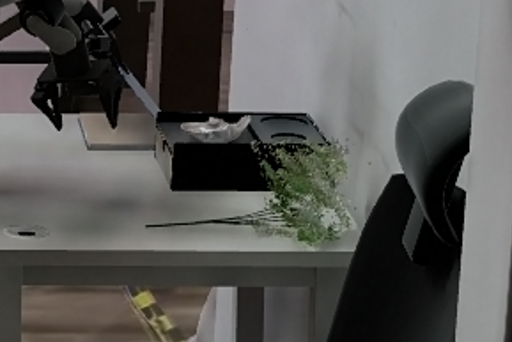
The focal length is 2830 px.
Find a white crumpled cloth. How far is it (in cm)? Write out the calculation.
Location: (229, 132)
Opposite edges: (184, 130), (242, 130)
Apparent size = 242 - 184 = 58 px
Physical size ≈ 9.6 cm
Distance = focal length · physical size / apparent size = 2830 · 9.6 / 58 = 468.4 cm
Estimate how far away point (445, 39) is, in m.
3.817
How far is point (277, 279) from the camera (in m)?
4.242
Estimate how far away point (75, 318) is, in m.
6.225
